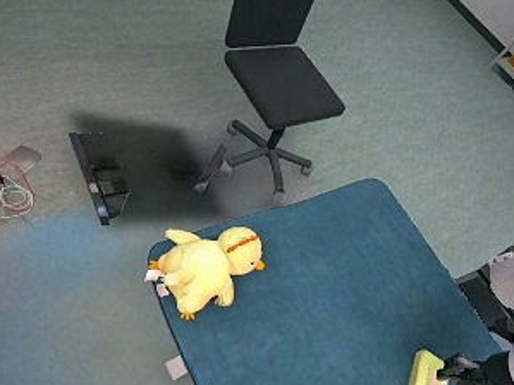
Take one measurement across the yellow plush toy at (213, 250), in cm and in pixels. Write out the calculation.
Real size ≈ 17.9 cm
Opposite edges: (172, 293), (238, 226)
Size in the image = sqrt((238 - 172)^2 + (293 - 226)^2) = 94 px
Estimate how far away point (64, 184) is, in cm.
146.1
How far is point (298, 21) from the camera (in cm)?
154.6
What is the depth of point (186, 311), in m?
0.613
